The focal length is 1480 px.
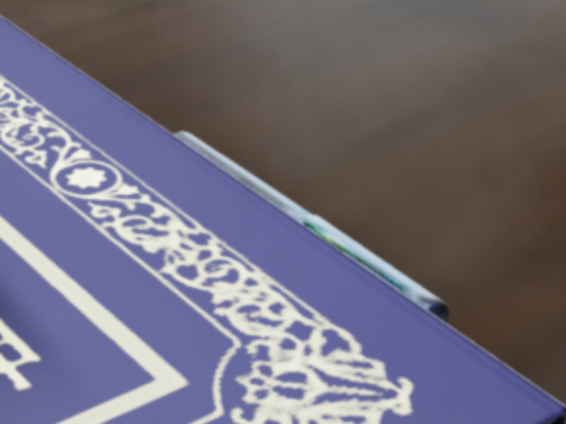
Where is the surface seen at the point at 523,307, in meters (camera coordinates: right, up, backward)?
(0.077, -0.031, -0.478)

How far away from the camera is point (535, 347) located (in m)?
0.46

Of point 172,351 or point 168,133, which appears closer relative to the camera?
point 172,351

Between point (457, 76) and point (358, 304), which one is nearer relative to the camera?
point (358, 304)

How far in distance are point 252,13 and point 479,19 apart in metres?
0.10

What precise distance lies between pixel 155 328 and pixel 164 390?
2.6 cm

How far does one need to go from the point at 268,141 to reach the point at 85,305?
0.19m

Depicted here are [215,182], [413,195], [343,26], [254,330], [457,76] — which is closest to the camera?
[254,330]

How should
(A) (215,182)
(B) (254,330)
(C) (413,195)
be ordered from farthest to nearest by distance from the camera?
(C) (413,195) > (A) (215,182) > (B) (254,330)

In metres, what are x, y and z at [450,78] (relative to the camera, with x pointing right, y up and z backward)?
(0.068, 0.054, -0.603)

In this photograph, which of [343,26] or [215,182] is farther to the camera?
[343,26]

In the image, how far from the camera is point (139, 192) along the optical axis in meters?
0.44

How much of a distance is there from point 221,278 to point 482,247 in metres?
0.13

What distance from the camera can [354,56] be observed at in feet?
2.04

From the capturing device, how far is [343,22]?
0.65 m

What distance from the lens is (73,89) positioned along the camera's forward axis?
497 mm

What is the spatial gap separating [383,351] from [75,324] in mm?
80

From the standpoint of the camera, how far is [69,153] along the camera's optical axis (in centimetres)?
46.0

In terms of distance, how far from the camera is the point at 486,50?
0.62 metres

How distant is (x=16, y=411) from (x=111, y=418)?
23mm

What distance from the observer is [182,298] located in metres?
0.40

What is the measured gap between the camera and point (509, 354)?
0.46 metres

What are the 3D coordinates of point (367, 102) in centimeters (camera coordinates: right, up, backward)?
(3.4, 4.4, -58.9)
